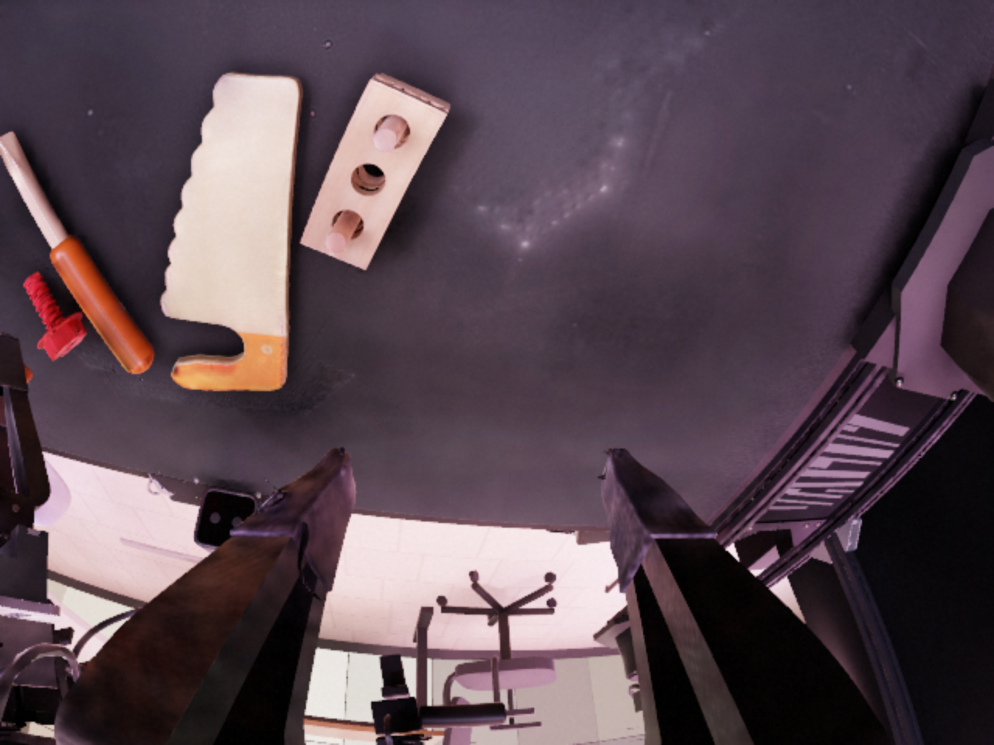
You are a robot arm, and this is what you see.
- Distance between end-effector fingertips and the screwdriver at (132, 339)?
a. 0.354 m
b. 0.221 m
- b
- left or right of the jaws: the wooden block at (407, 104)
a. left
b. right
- a
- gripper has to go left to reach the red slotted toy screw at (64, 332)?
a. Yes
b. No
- a
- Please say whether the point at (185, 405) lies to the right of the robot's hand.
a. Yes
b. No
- b
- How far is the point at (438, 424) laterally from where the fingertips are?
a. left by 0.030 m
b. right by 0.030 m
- a
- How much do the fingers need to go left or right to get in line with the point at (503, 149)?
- right by 0.007 m
